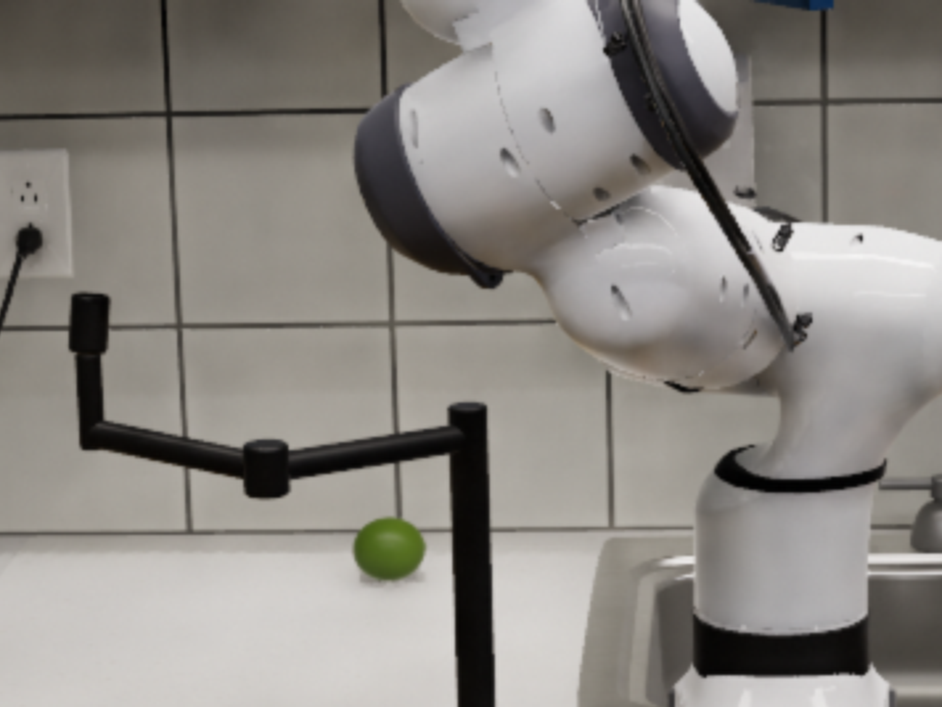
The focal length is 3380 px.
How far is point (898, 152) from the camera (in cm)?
310.5
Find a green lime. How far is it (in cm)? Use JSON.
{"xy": [392, 546], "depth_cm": 302.5}
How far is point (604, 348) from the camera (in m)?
1.865
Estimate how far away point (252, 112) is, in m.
3.144
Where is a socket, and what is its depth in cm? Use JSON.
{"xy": [25, 191], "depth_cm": 317.0}
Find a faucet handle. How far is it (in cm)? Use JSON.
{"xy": [938, 488], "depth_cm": 308.1}
